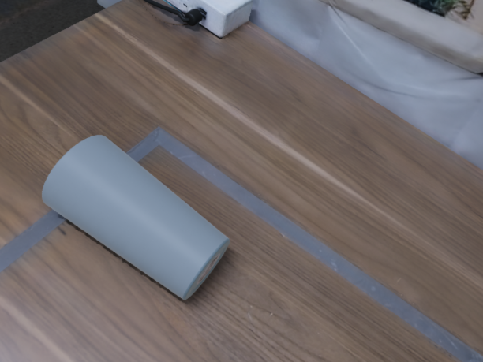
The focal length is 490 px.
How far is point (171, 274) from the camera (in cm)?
45.2
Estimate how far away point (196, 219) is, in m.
0.475
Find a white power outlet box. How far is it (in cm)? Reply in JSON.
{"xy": [219, 0], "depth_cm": 72.1}
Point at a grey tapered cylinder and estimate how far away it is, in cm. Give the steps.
Pixel: (169, 240)
Endpoints: (60, 159), (214, 267)
Size in the image = √((214 − 60)² + (267 − 159)²) = 188 px
Physical size ≈ 17.8 cm
Depth = focal length × physical size / size in the image = 490 × 17.8 / 188 = 46.4 cm
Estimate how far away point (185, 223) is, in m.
0.464
